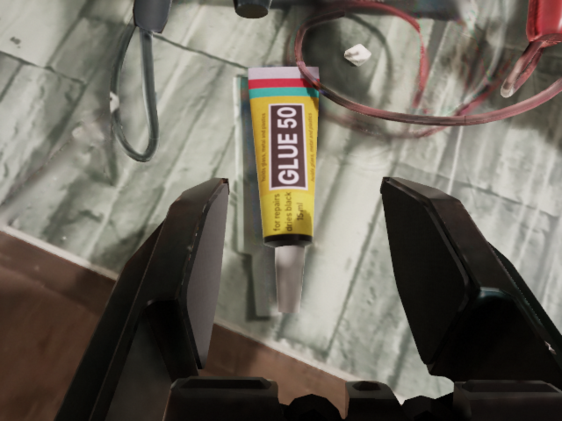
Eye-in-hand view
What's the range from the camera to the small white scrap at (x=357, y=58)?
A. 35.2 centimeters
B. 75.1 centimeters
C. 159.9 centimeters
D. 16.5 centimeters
D. 16.5 centimeters
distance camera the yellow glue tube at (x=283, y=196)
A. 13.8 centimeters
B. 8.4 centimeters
A. 13.8 centimeters
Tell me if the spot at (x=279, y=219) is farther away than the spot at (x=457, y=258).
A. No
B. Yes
B. Yes
